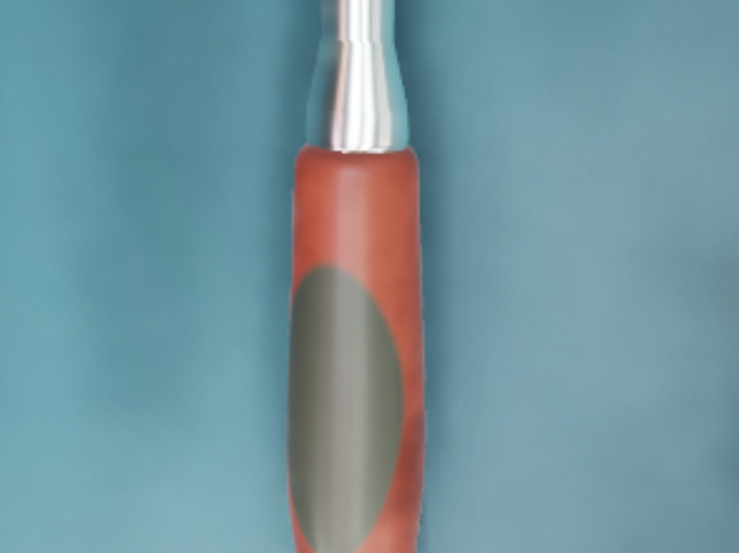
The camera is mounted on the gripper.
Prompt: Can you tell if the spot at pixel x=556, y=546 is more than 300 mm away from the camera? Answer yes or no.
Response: no

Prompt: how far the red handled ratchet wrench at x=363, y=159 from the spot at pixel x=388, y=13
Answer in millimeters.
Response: 21

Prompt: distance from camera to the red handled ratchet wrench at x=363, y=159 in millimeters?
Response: 105

